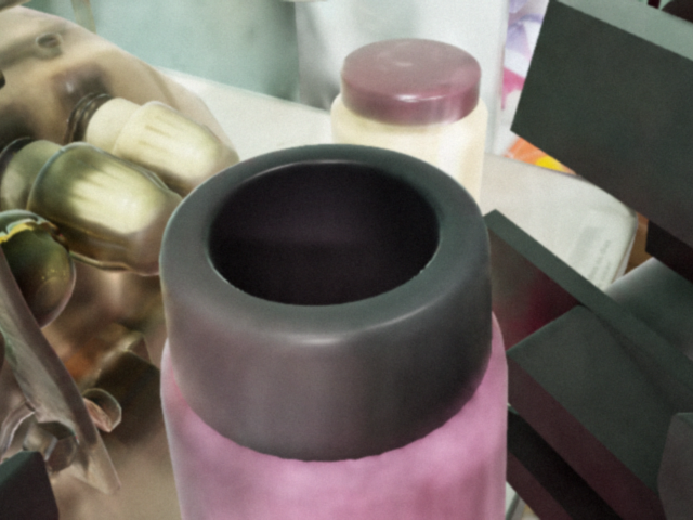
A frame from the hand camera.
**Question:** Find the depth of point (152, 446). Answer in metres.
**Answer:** 0.246 metres, roughly.

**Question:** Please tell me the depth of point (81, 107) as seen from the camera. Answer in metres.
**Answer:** The depth is 0.228 metres.

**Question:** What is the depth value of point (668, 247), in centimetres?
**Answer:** I'd say 16.0 centimetres.

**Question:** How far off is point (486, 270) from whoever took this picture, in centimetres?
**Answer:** About 9.8 centimetres from the camera.

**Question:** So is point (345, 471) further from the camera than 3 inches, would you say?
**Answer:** Yes

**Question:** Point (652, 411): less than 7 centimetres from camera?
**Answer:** No

